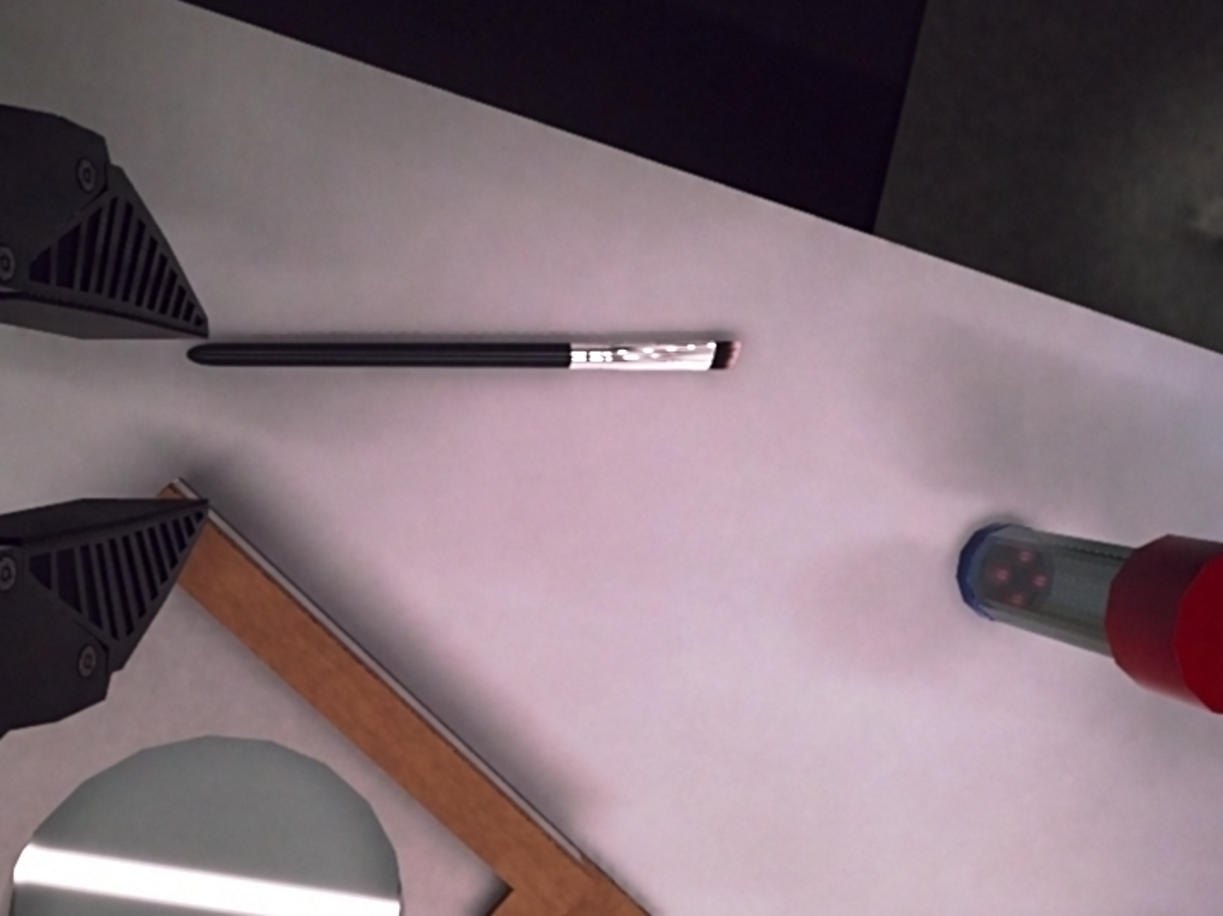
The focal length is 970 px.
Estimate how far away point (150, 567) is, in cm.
17.6
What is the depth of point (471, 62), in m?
0.59
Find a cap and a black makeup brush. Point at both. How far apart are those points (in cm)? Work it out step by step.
Cap: pixel (1193, 621), depth ≈ 22.0 cm
Black makeup brush: pixel (626, 359), depth ≈ 26.8 cm
Difference in the image plane ≈ 13.8 cm
Depth difference = 26.8 − 22.0 = 4.8 cm
Total distance = √(difference in the image plane² + depth difference²) = √(13.8² + 4.8²) = 14.6 cm
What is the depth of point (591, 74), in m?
0.61
